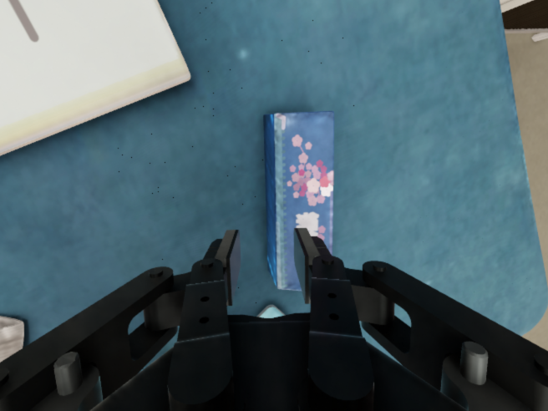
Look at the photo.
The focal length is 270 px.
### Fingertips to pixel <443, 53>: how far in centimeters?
28.8

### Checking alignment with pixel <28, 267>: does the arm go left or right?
left

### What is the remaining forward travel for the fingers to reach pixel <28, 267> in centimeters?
8.7

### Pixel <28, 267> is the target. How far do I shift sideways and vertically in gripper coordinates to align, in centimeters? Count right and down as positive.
[-21.0, 5.7]

